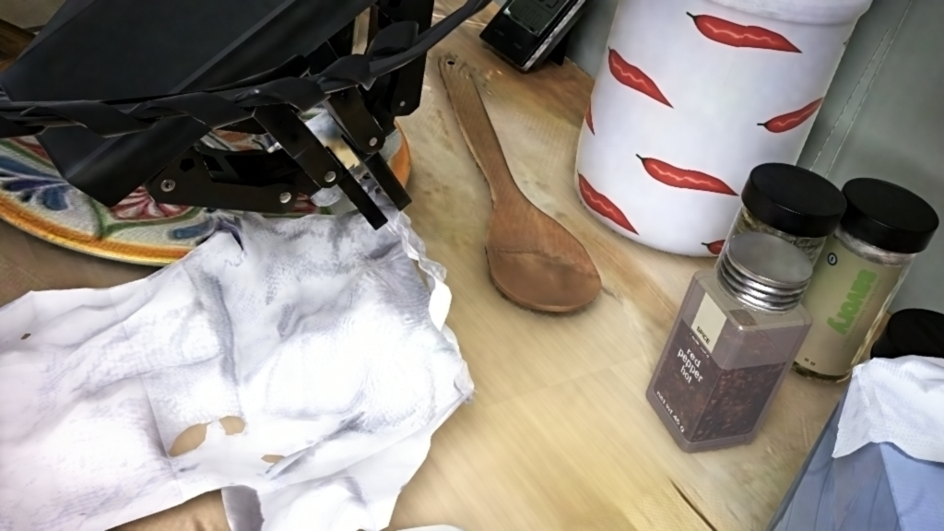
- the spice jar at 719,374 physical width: 2.3 inches
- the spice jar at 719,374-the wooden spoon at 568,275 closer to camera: the spice jar
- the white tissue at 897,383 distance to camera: 13.6 inches
